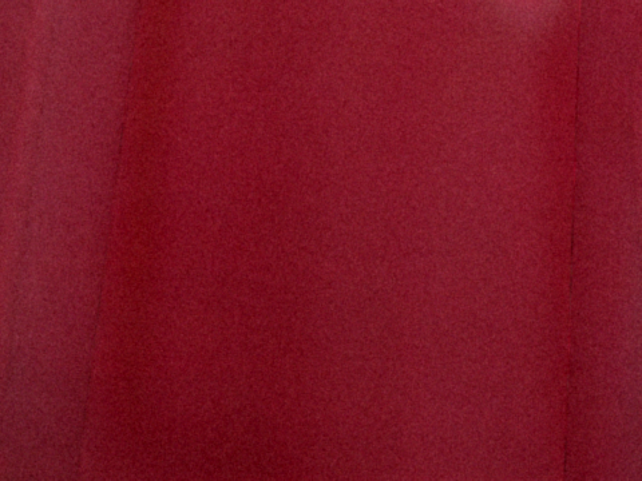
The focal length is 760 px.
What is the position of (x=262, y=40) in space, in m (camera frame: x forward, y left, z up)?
(0.053, 0.004, 0.014)

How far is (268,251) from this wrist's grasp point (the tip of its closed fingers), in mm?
26

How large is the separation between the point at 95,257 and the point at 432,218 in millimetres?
22

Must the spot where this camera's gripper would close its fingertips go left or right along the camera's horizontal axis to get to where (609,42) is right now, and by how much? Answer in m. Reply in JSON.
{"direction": "right", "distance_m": 0.018}

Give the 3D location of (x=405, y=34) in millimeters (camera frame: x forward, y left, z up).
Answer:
(52, -6, 14)

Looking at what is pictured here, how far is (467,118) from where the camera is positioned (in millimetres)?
51

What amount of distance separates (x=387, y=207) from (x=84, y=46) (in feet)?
0.079

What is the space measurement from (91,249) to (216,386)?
0.012 m

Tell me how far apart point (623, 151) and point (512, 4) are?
0.013 metres

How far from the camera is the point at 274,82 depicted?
0.052 m

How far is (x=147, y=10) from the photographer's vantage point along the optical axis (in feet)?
0.175

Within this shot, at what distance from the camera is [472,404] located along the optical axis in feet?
0.156

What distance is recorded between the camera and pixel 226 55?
5.3 cm

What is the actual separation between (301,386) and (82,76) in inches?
1.03

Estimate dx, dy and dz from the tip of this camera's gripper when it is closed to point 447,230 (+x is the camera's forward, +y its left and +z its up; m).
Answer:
(-0.025, -0.006, 0.005)

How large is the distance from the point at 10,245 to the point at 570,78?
0.128 ft

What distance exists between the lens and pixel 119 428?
0.157 ft

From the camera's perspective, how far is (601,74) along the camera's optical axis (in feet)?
0.170

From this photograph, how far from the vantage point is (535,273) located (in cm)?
4.9

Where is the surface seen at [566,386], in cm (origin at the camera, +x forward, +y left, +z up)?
(4.8, -1.5, -0.9)

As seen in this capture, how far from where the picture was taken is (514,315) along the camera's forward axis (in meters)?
0.049
